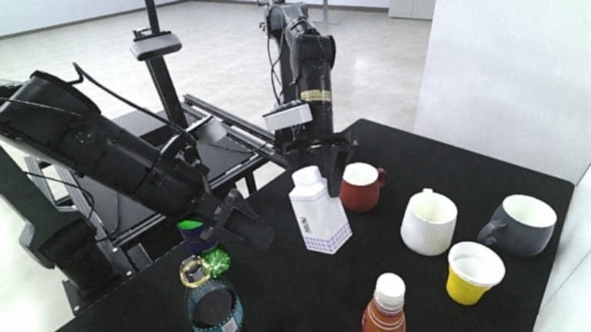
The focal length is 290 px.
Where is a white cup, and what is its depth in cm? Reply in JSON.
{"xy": [429, 211], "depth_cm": 60.9}
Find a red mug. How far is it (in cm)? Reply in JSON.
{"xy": [362, 185], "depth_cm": 61.8}
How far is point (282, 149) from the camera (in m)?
0.50
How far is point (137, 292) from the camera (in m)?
0.56
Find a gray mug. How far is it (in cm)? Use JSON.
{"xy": [526, 225], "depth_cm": 49.9}
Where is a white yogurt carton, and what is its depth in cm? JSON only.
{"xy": [319, 225], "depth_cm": 42.3}
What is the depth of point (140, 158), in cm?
27.4
